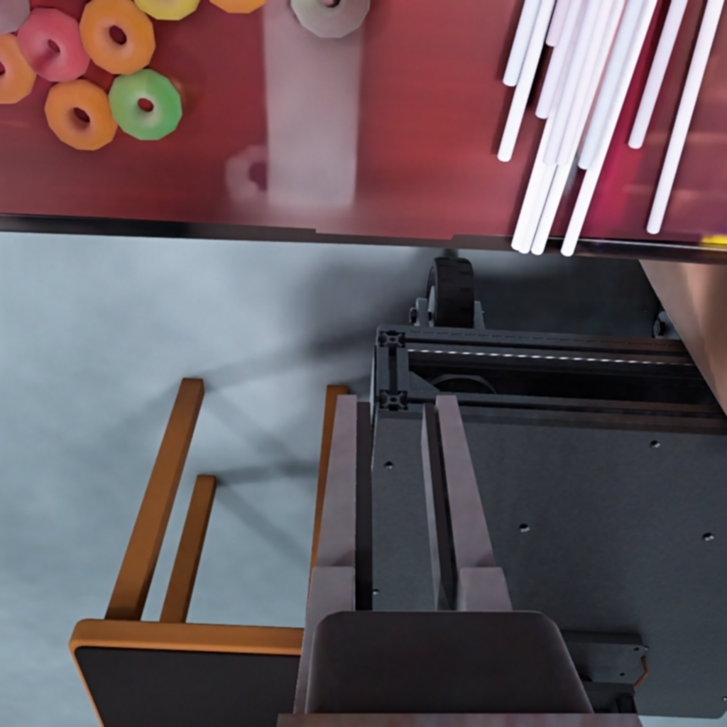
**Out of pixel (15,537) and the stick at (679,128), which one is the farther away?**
pixel (15,537)

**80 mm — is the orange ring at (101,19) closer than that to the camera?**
No.

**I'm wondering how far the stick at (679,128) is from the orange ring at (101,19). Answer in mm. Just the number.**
142

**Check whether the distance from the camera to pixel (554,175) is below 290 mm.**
Yes.

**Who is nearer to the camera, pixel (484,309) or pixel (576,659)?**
pixel (576,659)

